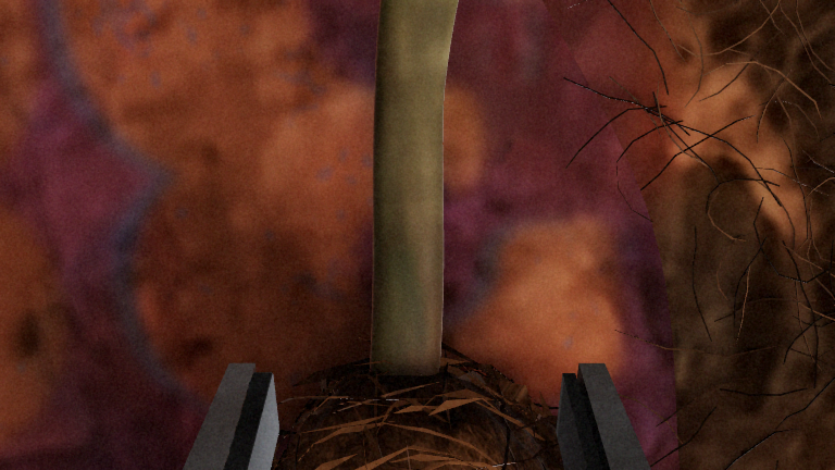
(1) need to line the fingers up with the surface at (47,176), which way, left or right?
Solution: left
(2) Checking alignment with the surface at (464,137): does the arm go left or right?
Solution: Right.
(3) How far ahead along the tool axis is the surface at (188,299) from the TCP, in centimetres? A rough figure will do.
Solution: Still 9 centimetres.
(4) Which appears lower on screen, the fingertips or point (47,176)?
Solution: In the photo, the fingertips appear lower than point (47,176).
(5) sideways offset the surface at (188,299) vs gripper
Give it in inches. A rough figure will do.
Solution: Probably 3 inches to the left.
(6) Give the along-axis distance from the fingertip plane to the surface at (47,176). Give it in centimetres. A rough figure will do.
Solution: Close to 10 centimetres.
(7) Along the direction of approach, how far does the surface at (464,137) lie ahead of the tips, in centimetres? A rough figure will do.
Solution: Something like 11 centimetres.
